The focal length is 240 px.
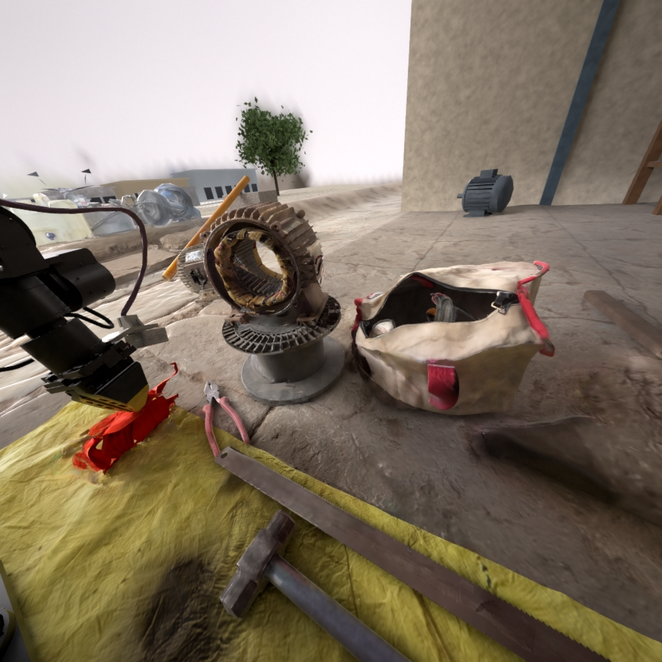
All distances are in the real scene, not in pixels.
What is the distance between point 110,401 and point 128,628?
23.0 cm

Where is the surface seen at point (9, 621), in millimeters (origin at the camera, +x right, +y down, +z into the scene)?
(-299, 270, 227)

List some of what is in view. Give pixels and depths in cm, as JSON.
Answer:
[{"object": "steel hammer", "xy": [262, 568], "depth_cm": 24.6}, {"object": "motor stator", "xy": [233, 260], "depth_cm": 44.2}, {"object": "red handled pliers", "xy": [211, 393], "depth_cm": 51.4}, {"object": "long saw blade", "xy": [425, 579], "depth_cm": 24.1}, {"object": "grey wire spool", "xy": [315, 357], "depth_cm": 51.6}, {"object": "red cloth", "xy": [113, 437], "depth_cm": 37.4}]

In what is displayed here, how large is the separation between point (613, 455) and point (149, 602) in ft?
1.89

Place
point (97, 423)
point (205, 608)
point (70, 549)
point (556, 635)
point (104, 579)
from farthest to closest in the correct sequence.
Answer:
point (97, 423), point (70, 549), point (104, 579), point (205, 608), point (556, 635)

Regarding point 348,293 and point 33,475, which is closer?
point 33,475

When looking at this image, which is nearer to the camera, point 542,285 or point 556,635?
point 556,635

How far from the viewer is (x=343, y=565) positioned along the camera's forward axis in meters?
0.27

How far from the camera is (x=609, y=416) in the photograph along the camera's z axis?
1.179ft

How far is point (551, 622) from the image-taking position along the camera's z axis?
0.692ft

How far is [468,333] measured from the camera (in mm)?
300

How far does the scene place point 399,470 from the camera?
357 millimetres

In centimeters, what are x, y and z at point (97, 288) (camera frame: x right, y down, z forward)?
(-32.0, -5.9, 33.4)

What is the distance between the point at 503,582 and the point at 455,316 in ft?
0.96

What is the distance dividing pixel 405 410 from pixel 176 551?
1.212 ft

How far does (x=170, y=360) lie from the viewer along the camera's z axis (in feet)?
2.13

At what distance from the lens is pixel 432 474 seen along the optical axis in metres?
0.34

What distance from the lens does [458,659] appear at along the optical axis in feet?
0.69
